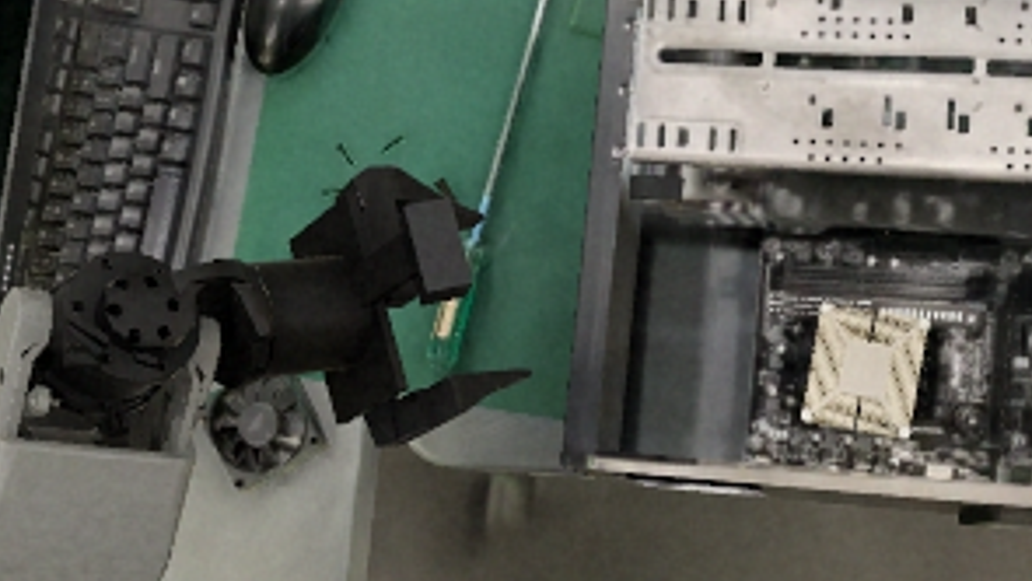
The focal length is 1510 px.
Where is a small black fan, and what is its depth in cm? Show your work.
Pixel: (264, 428)
Opposite edges: (213, 450), (310, 402)
Size in pixels = √((310 - 213)² + (450 - 402)²) = 108 px
Actual size ≈ 8.0 cm
Distance = focal length × actual size / size in pixels = 1510 × 8.0 / 108 = 111.9 cm
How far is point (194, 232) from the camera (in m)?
1.09
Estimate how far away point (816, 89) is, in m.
0.87
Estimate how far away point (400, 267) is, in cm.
69.6
